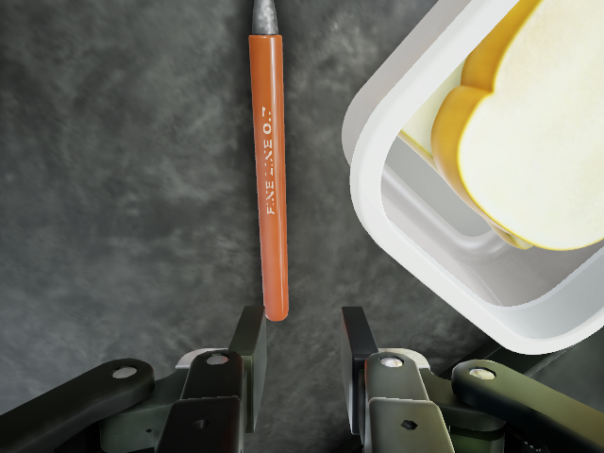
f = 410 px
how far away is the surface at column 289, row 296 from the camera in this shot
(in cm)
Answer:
20.9 cm.
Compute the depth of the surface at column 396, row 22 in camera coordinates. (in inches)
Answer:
6.3 in.
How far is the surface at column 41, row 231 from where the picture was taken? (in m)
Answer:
0.172 m.
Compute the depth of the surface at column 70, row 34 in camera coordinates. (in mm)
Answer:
143 mm.
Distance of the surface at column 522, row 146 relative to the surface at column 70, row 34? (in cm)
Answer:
16.2 cm.
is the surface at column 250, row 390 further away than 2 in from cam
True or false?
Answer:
True.
